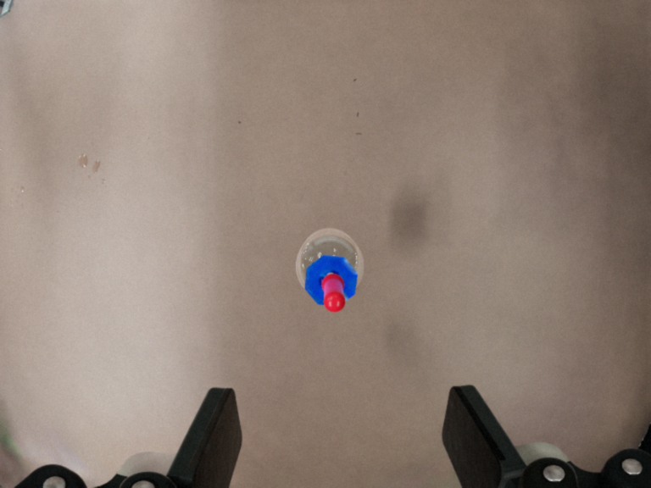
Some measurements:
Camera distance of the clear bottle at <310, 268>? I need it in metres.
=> 0.233
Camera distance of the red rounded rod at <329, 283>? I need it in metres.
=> 0.217
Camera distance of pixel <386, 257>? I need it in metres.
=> 0.338
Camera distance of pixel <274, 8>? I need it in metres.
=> 0.298
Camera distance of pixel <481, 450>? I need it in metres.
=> 0.063
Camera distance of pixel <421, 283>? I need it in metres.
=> 0.342
